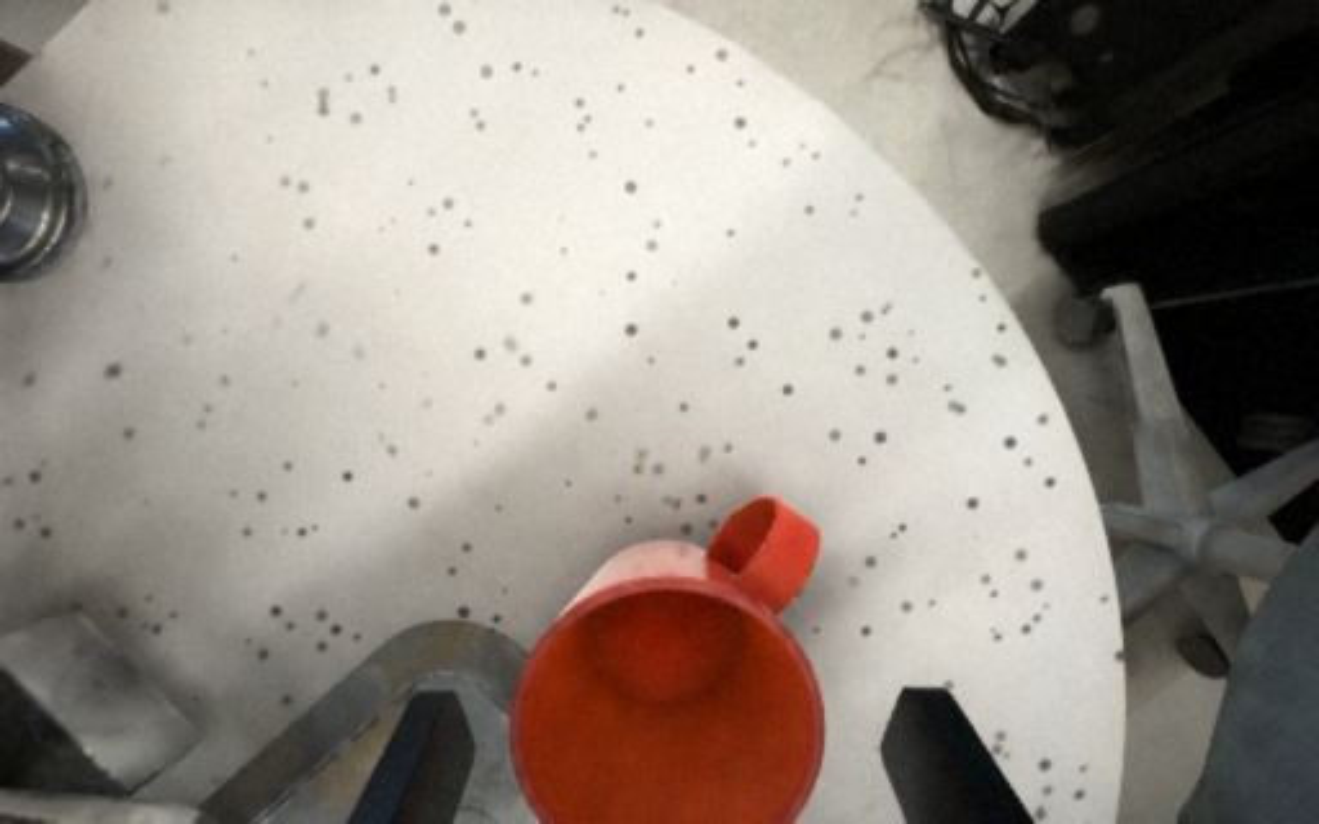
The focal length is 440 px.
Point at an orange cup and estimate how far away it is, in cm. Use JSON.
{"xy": [619, 678], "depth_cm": 11.8}
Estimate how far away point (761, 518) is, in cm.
10.7
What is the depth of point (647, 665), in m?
0.117
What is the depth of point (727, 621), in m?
0.117
